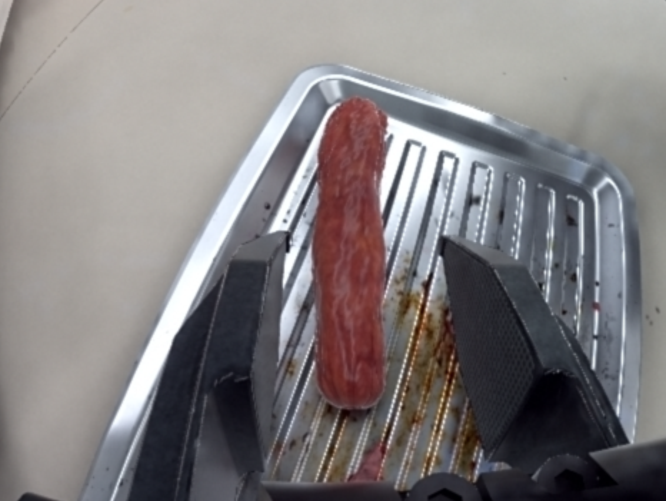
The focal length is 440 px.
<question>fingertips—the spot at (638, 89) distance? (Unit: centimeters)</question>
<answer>about 19.0 centimeters</answer>
